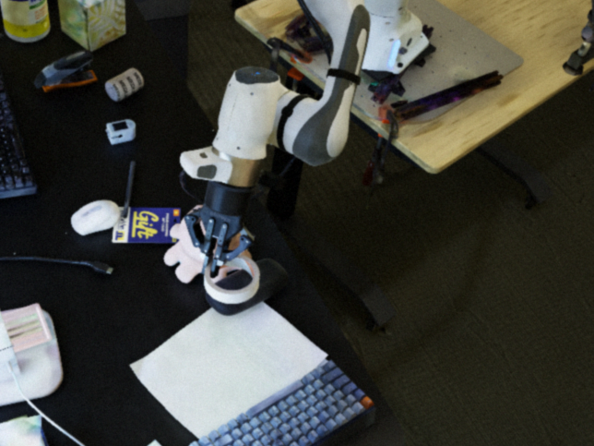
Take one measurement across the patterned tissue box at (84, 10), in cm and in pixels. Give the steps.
Physical size: about 16.0 cm
Edge pixels: (59, 13), (125, 6)
Size in pixels = sqrt((125 - 59)^2 + (13 - 6)^2) = 66 px
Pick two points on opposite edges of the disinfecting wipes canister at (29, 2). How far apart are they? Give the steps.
Physical size: about 10.6 cm
Edge pixels: (0, 6), (46, 0)
Size in pixels = sqrt((46 - 0)^2 + (6 - 0)^2) = 46 px
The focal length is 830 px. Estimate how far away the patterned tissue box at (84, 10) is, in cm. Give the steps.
Depth = focal length * physical size / size in pixels = 830 * 16.0 / 66 = 201.2 cm
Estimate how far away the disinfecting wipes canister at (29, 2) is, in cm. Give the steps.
Depth = focal length * physical size / size in pixels = 830 * 10.6 / 46 = 191.3 cm
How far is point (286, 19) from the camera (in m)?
2.08
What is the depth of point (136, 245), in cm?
162.9
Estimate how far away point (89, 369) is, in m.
1.45
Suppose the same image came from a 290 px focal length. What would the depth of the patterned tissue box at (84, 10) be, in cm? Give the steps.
Depth = focal length * physical size / size in pixels = 290 * 16.0 / 66 = 70.3 cm
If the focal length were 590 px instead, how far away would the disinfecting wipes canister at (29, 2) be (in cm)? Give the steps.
Depth = focal length * physical size / size in pixels = 590 * 10.6 / 46 = 136.0 cm
